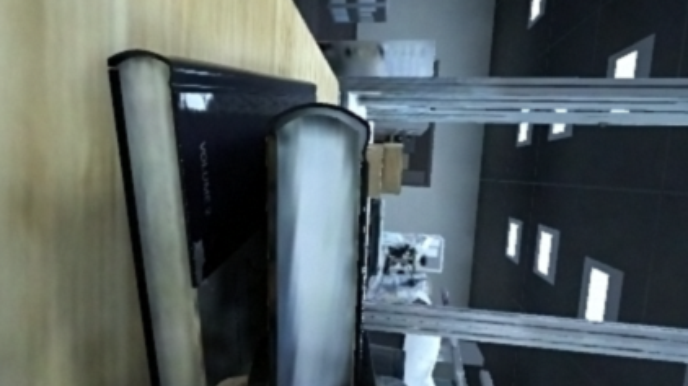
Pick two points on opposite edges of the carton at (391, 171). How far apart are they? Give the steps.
True size ≈ 19.5 cm
Opposite edges: (390, 193), (393, 143)
Size in the image = √((393 − 390)² + (193 − 143)²) = 50 px
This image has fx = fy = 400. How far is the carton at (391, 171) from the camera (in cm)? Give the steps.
Distance = focal length × true size ÷ size in the image = 400 × 19.5 ÷ 50 = 156.0 cm
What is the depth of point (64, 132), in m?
0.14
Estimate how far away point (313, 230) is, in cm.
12.6
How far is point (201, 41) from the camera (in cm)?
23.0
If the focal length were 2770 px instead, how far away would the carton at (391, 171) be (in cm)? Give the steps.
Distance = focal length × true size ÷ size in the image = 2770 × 19.5 ÷ 50 = 1080.3 cm
